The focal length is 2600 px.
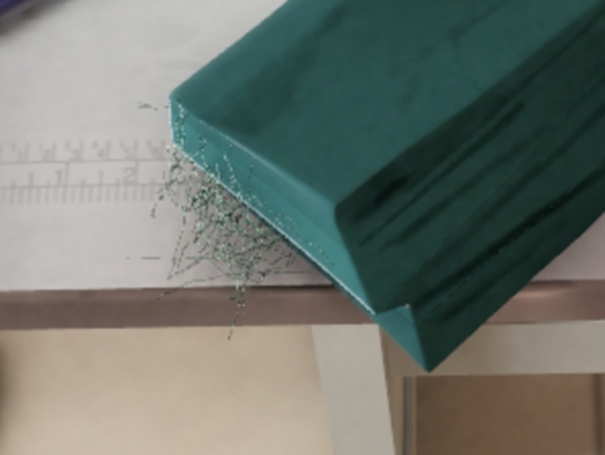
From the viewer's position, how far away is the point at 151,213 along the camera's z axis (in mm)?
907

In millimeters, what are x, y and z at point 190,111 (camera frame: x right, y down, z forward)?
(-38, -40, 887)

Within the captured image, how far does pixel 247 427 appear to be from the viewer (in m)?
1.677

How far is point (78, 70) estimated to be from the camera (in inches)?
37.99

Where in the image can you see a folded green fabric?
(396, 68)

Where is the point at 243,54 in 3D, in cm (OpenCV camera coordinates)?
(-2.0, -6.0, 90.1)

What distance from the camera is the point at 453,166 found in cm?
88.3

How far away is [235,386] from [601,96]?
81.1cm

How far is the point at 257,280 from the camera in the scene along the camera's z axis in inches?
35.94

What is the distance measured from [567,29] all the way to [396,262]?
10.0 centimetres

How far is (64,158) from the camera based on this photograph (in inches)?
37.24

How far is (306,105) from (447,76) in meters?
0.049

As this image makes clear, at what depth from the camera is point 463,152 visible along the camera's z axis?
2.900ft

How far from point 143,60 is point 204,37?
0.024 metres

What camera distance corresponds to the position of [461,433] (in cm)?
166.4
